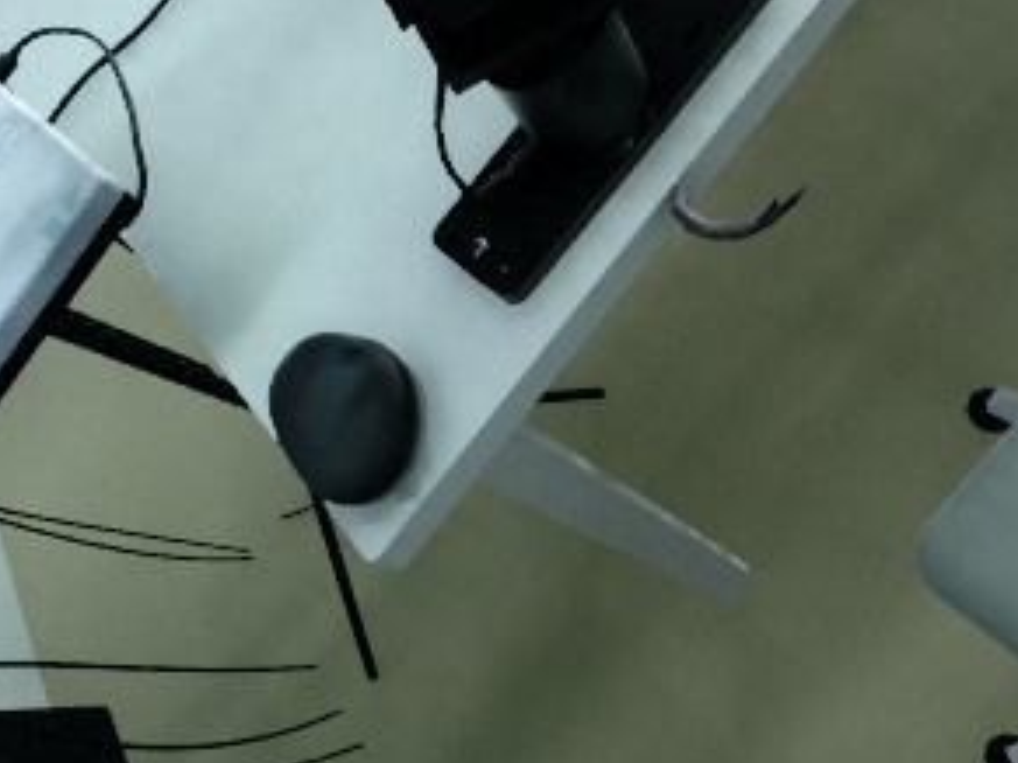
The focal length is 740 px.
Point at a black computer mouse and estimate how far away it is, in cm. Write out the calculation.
Pixel: (369, 411)
Opposite edges: (348, 333), (348, 507)
Size in the image = 507 - 333 = 174 px
True size: about 8.4 cm
Distance = focal length * true size / size in the image = 740 * 8.4 / 174 = 35.7 cm
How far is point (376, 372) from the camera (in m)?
0.344
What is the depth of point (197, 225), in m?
0.520
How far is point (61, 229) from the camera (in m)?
0.370
